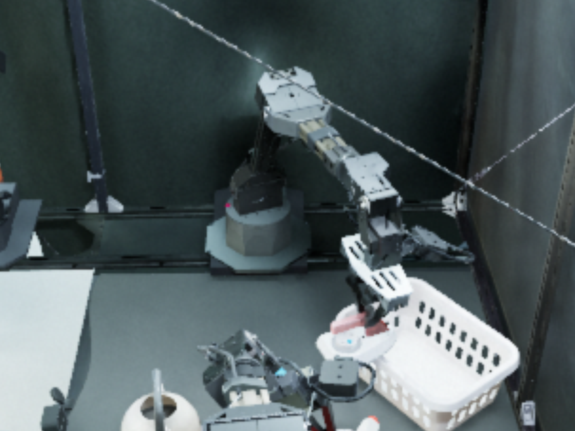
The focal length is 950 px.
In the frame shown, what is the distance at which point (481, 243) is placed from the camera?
190.0 cm

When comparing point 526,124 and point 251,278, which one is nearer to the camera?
point 526,124

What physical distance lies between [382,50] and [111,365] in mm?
763

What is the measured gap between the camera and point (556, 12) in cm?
137.8

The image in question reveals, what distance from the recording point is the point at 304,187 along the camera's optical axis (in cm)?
202.7

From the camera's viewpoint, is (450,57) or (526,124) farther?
(450,57)

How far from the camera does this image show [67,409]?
5.130 ft

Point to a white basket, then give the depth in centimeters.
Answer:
(439,401), 141.7 centimeters

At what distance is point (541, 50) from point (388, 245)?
1.355ft

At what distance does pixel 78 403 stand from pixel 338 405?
42.2cm

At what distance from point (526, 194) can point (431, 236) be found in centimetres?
23.3

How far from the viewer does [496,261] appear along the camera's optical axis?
175.8 cm

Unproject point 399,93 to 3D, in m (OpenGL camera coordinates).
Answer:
(0.221, 0.239, -1.866)

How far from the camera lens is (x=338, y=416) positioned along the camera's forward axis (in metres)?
1.54

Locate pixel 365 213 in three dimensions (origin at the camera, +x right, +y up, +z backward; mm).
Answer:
(108, 3, -1311)

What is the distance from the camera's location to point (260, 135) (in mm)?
1672

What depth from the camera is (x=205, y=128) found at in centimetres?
193.2
